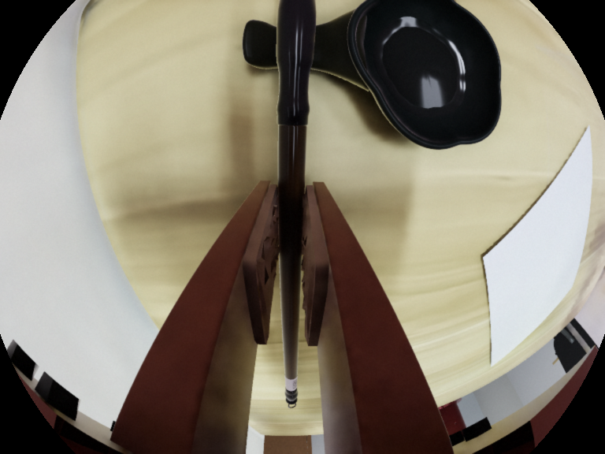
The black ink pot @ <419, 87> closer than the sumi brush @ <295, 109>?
No
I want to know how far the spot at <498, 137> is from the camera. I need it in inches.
3 inches
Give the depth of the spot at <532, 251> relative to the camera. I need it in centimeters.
11 centimeters
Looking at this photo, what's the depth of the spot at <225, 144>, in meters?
0.08 meters
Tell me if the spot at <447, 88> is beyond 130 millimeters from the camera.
No
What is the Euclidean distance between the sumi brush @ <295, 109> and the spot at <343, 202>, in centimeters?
5 centimeters
